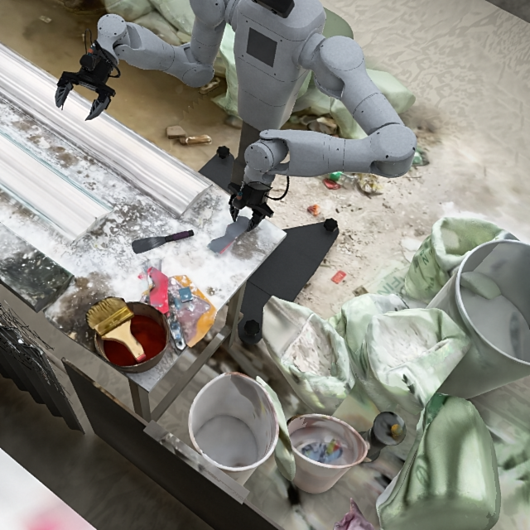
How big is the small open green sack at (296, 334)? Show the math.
Real size ≈ 41.1 cm
Edges: (271, 297), (342, 400)
Size in pixels = √((342 − 271)² + (400 − 297)²) = 125 px
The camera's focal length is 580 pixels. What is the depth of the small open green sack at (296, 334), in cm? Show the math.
Distance = focal length × real size / size in pixels = 580 × 41.1 / 125 = 190.7 cm
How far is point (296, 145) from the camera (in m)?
1.41
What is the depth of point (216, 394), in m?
1.74
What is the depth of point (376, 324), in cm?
189.2
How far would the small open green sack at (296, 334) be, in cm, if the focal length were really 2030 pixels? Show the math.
Distance = focal length × real size / size in pixels = 2030 × 41.1 / 125 = 667.5 cm
